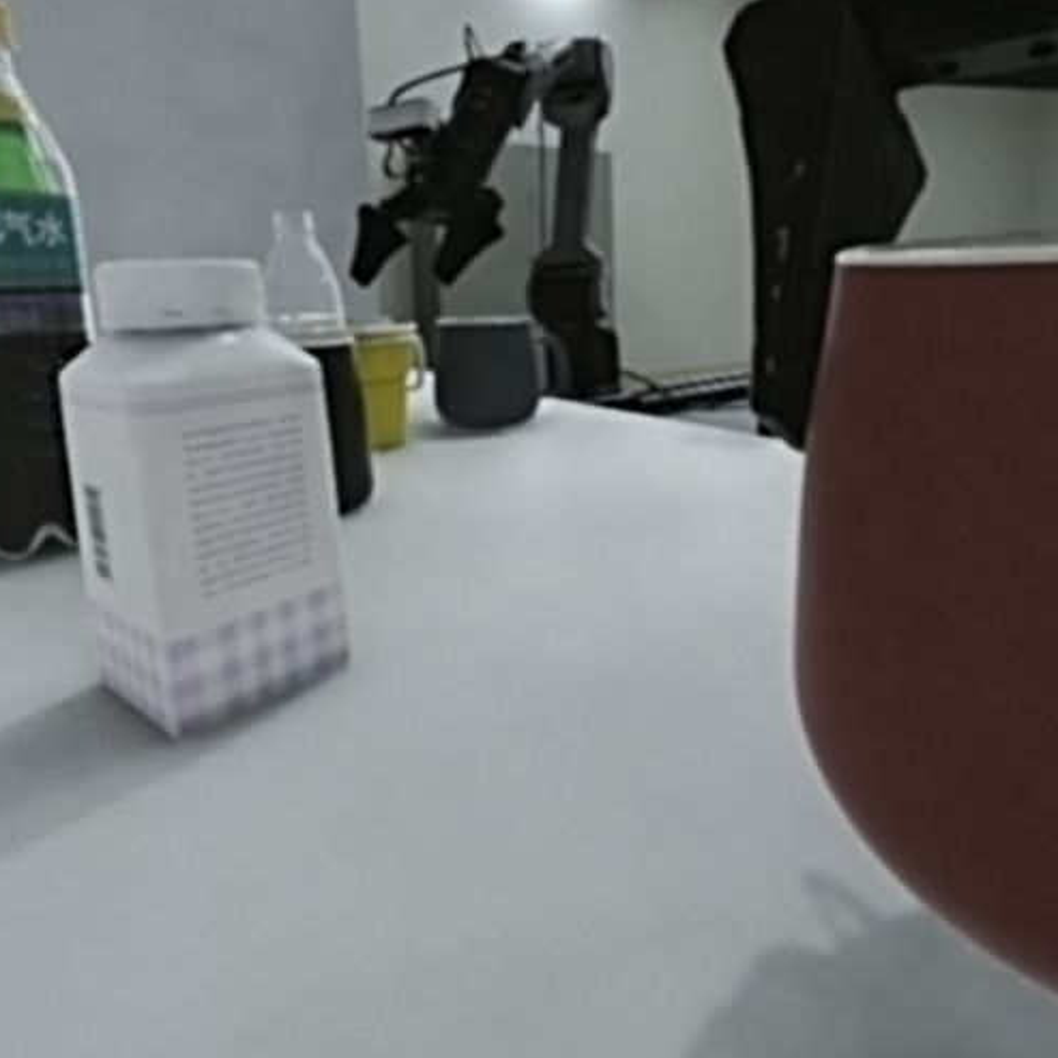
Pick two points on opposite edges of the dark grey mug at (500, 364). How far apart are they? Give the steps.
Actual span: about 8.9 cm
Edges: (500, 318), (500, 429)
Apparent span = 429 - 318 = 111 px
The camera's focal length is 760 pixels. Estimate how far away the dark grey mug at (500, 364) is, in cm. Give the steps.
Distance = focal length * actual span / apparent span = 760 * 8.9 / 111 = 60.9 cm
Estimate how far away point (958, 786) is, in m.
0.082
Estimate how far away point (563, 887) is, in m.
0.147
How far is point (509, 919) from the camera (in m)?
0.140
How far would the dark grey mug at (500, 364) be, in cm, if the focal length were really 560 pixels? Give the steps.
Distance = focal length * actual span / apparent span = 560 * 8.9 / 111 = 44.9 cm
